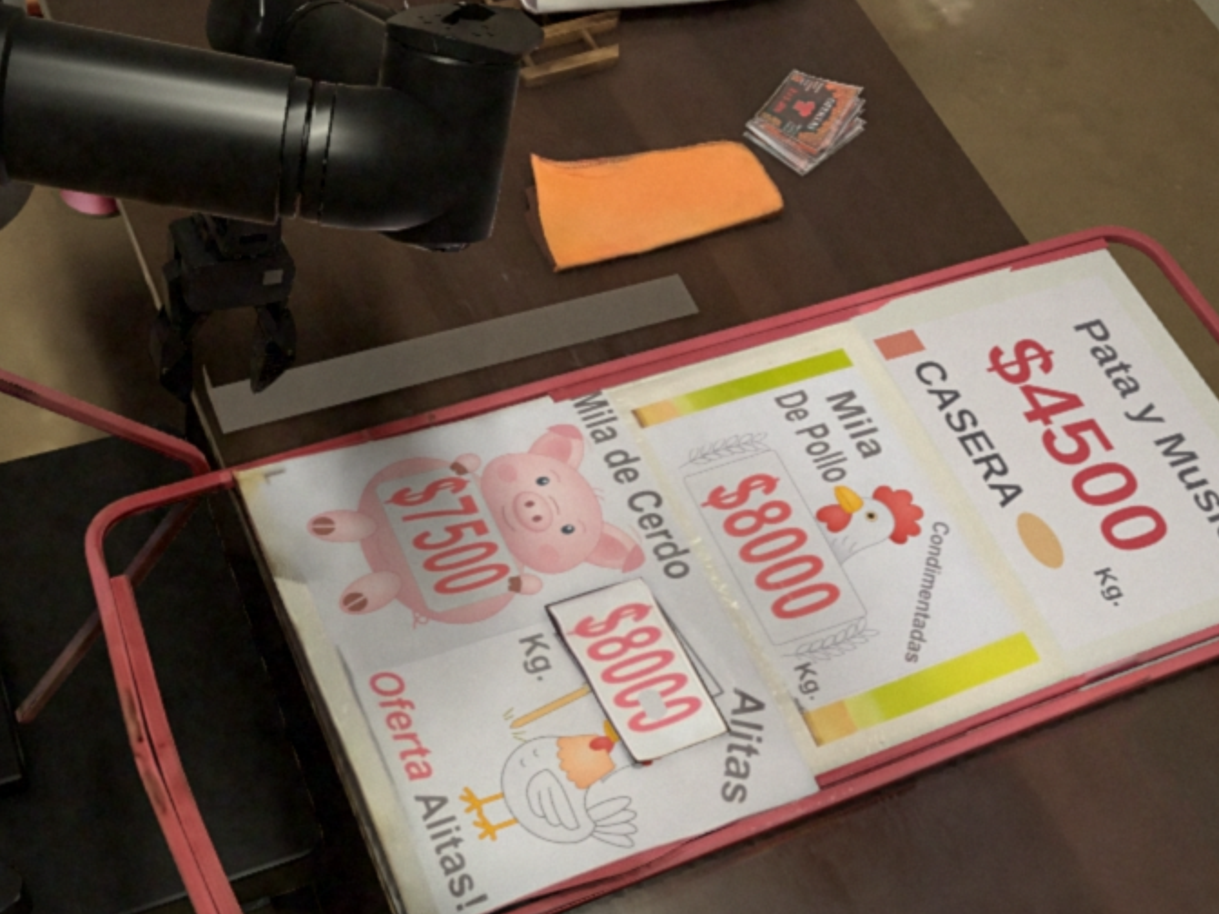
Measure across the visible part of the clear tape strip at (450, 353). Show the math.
True size ≈ 43.3 cm
Edge pixels: (210, 400), (696, 305)
Size in pixels = sqrt((696 - 210)^2 + (400 - 305)^2) = 495 px
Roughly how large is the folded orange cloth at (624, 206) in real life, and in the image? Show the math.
True size ≈ 24.5 cm
Edge pixels: (524, 214), (781, 196)
Size in pixels = sqrt((781 - 524)^2 + (214 - 196)^2) = 258 px
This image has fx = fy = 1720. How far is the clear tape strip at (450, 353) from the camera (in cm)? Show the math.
Distance from the camera = focal length * true size / size in pixels = 1720 * 43.3 / 495 = 150.5 cm
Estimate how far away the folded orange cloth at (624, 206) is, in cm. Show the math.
Distance from the camera = focal length * true size / size in pixels = 1720 * 24.5 / 258 = 163.3 cm
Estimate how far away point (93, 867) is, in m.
1.702
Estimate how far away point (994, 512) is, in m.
1.470
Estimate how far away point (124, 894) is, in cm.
169.1
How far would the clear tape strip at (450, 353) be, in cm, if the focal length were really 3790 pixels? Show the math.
Distance from the camera = focal length * true size / size in pixels = 3790 * 43.3 / 495 = 331.5 cm
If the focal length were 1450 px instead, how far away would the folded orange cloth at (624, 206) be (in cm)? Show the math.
Distance from the camera = focal length * true size / size in pixels = 1450 * 24.5 / 258 = 137.7 cm
